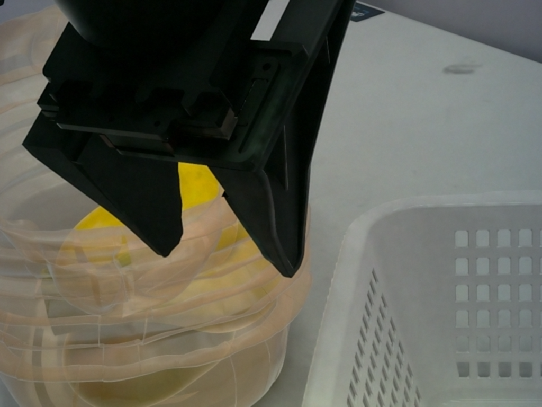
### Let me know the depth of the spot at pixel [393, 29].
122.5 centimeters or so.

### What is the distance between the camera and the white plastic basket near [399, 234]?
I'd say 68.5 centimeters.

### Give me the depth of the spot at pixel [523, 74].
Approximately 110.5 centimeters.

### Based on this photo, what's the distance between the spot at pixel [97, 60] and the white plastic basket near [399, 234]?
Looks like 24.5 centimeters.

### What's the camera's distance to the spot at pixel [368, 291]?
About 64.3 centimeters from the camera.

### distance from camera to the spot at pixel [518, 41]?
117.5 centimeters from the camera.

### If I'm looking through this camera, how far away is the spot at pixel [97, 60]?
It's roughly 48.5 centimeters from the lens.

### Work out how far the spot at pixel [94, 107] is from the camera's viewpoint.
It's 48.1 centimeters away.

